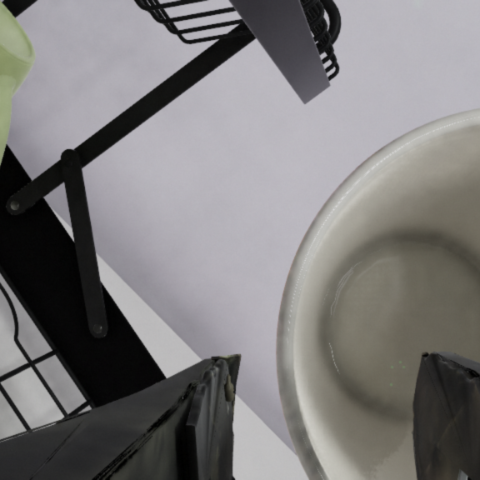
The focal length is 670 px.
Q: For a straight-on approach to point (367, 434), what lateral and vertical repositioning does the gripper need first? Give it in cm.
A: Approximately 1.7 cm right and 5.8 cm down.
Q: What's the remaining forward stroke to point (358, 332)? Give it in cm.
A: 9.9 cm.
Q: Relative to my fingertips, how far to the side is point (388, 210)? Give it in cm.
A: I'd say 2.3 cm right.
Q: How far must the jaws travel forward to reach the level of point (367, 434)? Give it in cm.
A: Roughly 7.0 cm ahead of the tips.
Q: fingertips to point (388, 210), forward component along the tool axis only? Give it in cm.
A: Close to 9.1 cm.
Q: What lateral correction lines the TCP up with point (358, 332)? Give it in cm.
A: 1.7 cm right or so.
